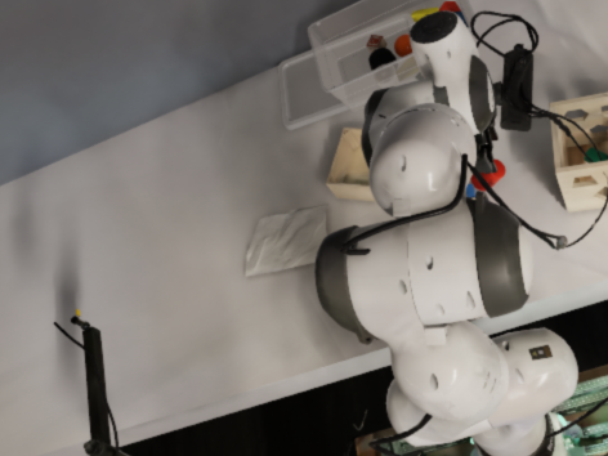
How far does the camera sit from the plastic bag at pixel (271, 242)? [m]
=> 1.61
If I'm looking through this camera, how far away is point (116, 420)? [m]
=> 1.58
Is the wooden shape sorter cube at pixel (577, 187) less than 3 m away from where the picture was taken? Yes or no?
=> yes
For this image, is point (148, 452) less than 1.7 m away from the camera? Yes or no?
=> no
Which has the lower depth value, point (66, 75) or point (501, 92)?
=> point (501, 92)
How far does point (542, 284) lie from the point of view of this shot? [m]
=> 1.34
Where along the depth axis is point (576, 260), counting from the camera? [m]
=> 1.33
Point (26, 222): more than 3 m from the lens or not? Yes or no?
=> no
